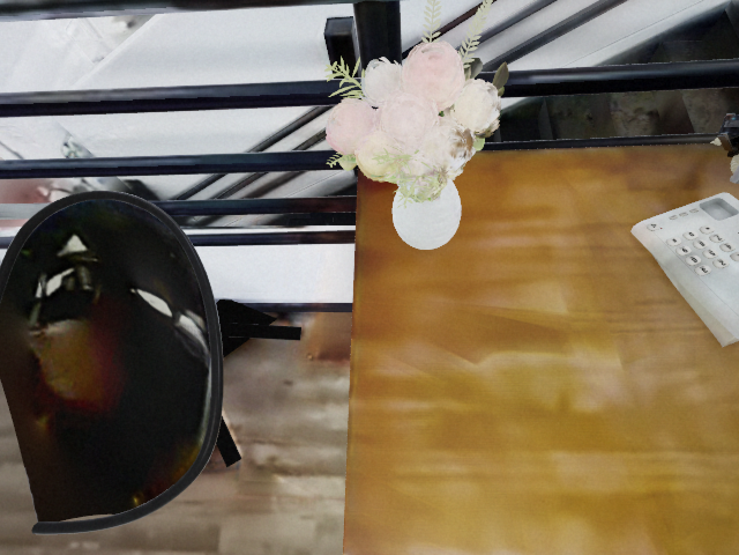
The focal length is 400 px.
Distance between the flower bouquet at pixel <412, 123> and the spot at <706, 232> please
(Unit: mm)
My estimate is 502mm.

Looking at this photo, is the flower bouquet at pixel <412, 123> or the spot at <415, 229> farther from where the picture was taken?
Looks like the spot at <415, 229>.

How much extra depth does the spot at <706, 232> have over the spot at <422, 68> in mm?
My estimate is 202mm.

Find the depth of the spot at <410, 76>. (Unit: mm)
Around 351mm.

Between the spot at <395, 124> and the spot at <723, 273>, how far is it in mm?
Approximately 503mm.

